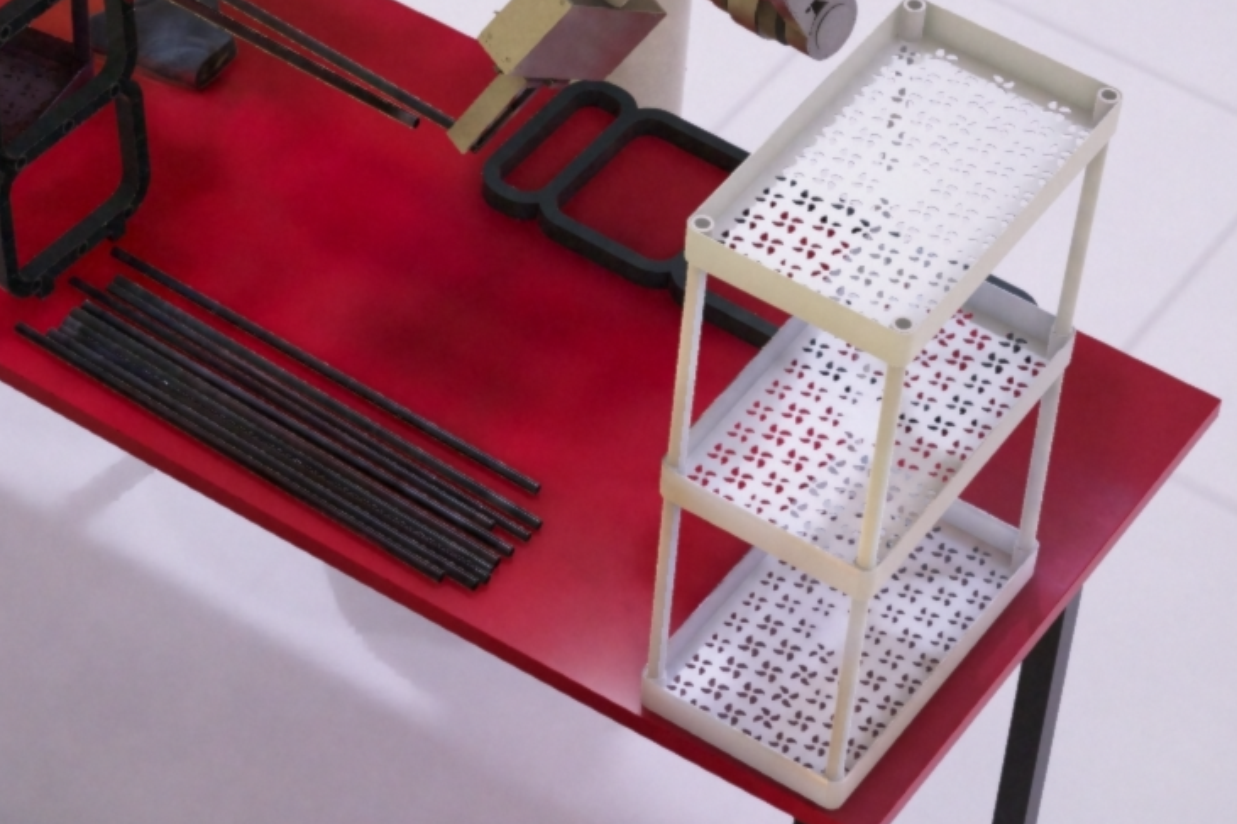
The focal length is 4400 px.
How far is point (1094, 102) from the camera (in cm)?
360.8
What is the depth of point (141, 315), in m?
4.18
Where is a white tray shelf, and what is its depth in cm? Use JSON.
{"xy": [894, 352], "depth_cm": 339.3}
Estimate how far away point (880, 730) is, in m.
3.85
